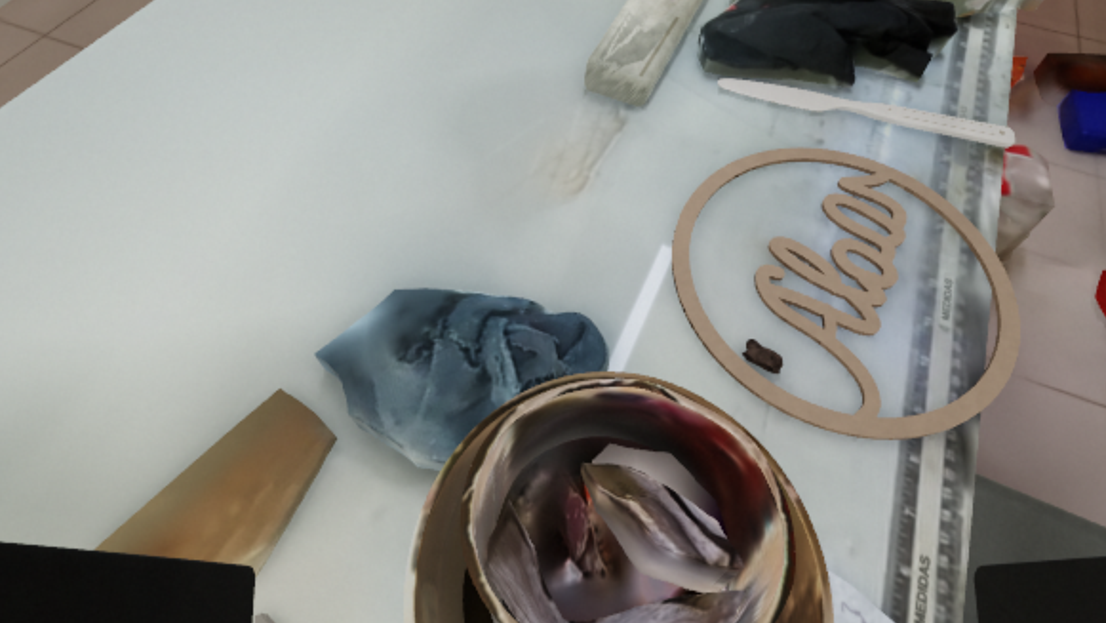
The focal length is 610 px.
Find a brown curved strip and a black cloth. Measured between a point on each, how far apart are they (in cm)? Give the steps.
Brown curved strip: at (206, 517), depth ≈ 25.4 cm
Black cloth: at (867, 29), depth ≈ 42.1 cm
Offset across the image ≈ 44.7 cm
Depth offset = 42.1 - 25.4 = 16.7 cm
Straight-line distance = √(offset across the image² + depth offset²) = √(44.7² + 16.7²) = 47.7 cm
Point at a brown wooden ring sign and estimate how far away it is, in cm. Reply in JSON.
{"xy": [867, 383], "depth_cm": 30.1}
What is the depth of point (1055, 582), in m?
0.063
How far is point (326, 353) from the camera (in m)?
0.289
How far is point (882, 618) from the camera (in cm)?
24.7
